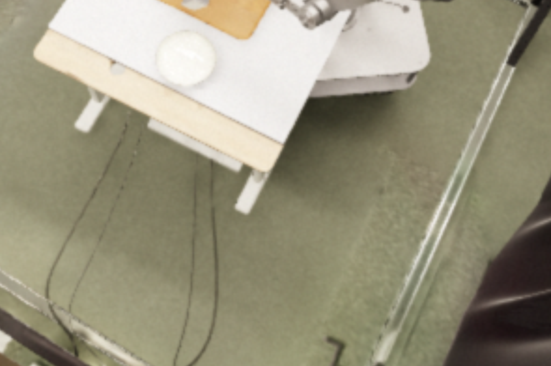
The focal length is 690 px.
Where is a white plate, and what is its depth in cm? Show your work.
Pixel: (183, 62)
Edges: (165, 37), (206, 78)
Span in the image = sqrt((206 - 165)**2 + (78 - 37)**2) = 58 px
Real span ~ 17.8 cm
Distance = focal length * real span / span in the image = 690 * 17.8 / 58 = 211.8 cm
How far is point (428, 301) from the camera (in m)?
2.54
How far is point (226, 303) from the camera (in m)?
2.50
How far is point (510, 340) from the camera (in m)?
2.13
